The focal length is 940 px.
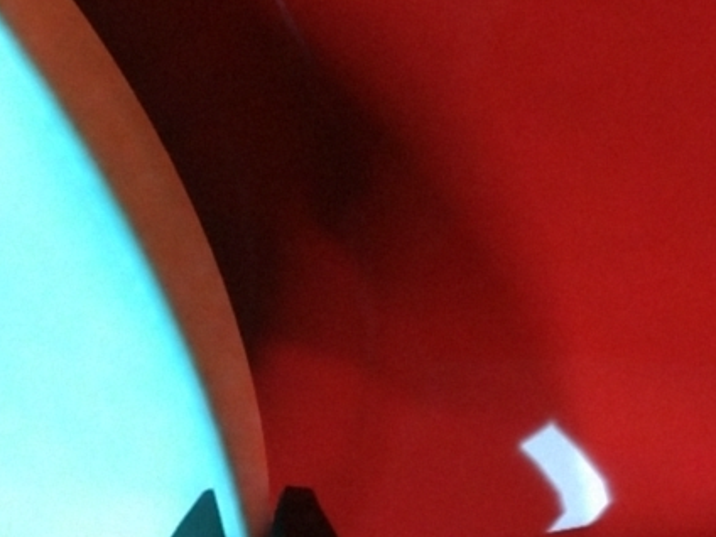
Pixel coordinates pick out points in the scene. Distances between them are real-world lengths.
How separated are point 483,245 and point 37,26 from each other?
0.053m

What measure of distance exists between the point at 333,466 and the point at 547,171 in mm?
54

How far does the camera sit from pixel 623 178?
91 mm

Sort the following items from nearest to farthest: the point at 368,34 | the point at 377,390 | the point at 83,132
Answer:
the point at 83,132 < the point at 368,34 < the point at 377,390

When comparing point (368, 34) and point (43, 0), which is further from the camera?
point (368, 34)

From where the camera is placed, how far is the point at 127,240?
6.5cm

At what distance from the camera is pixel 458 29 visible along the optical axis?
9.0cm

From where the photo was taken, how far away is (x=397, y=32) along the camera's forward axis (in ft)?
0.301

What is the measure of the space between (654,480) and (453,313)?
1.09 inches

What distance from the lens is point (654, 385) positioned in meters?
0.101

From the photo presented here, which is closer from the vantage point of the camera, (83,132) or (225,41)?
(83,132)

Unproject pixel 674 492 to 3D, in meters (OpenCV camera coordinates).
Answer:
(0.034, 0.024, 0.106)

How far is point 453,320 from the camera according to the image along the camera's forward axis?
106 millimetres

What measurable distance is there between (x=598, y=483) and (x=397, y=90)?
50 millimetres

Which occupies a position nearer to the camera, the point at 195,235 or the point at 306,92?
the point at 195,235

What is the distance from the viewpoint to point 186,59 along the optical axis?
0.105 meters

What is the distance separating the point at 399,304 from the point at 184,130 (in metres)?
0.032

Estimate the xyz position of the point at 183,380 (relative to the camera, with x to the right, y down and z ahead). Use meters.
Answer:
(-0.013, 0.008, 0.070)

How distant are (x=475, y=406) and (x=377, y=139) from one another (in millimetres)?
34

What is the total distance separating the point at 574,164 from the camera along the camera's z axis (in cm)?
9.2

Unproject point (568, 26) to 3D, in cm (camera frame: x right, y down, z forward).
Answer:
(1.9, -2.2, 8.6)

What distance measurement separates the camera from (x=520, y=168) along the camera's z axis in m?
0.094

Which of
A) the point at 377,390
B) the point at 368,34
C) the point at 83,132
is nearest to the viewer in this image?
the point at 83,132
